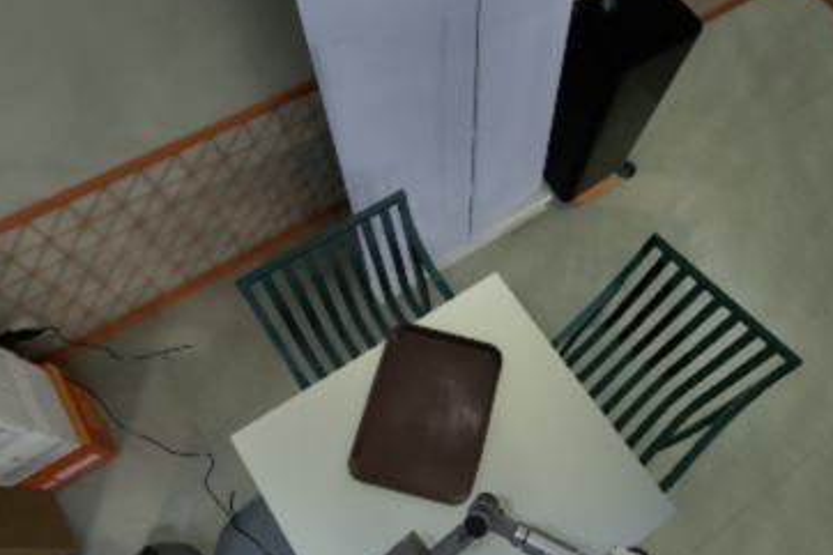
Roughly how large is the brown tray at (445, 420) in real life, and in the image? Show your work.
True size ≈ 41.8 cm
Opposite edges: (405, 494), (448, 331)
Size in the image = √((448 − 405)² + (494 − 331)²) = 169 px
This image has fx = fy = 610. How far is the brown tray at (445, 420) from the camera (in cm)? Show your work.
Depth = focal length × true size / size in the image = 610 × 41.8 / 169 = 150.9 cm
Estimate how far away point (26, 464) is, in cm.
179.8
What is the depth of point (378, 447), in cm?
148.7
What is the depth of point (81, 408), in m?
2.06
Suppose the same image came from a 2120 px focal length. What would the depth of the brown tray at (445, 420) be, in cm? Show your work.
Depth = focal length × true size / size in the image = 2120 × 41.8 / 169 = 524.4 cm
